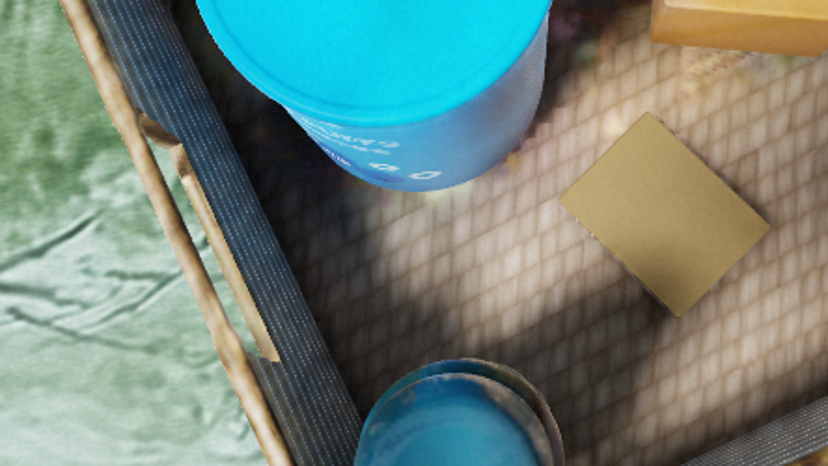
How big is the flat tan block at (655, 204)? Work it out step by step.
Real span: about 6.4 cm
Endpoints: (603, 152), (724, 273)
Span in pixels = sqrt((724 - 603)^2 + (273 - 152)^2) = 171 px
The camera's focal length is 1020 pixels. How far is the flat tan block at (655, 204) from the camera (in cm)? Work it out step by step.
Depth = focal length * real span / span in pixels = 1020 * 6.4 / 171 = 38.2 cm
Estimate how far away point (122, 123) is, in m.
0.268
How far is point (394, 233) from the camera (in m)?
0.386
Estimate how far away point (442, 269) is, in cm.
38.5
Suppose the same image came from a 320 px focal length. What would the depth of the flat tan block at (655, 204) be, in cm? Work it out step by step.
Depth = focal length * real span / span in pixels = 320 * 6.4 / 171 = 12.0 cm
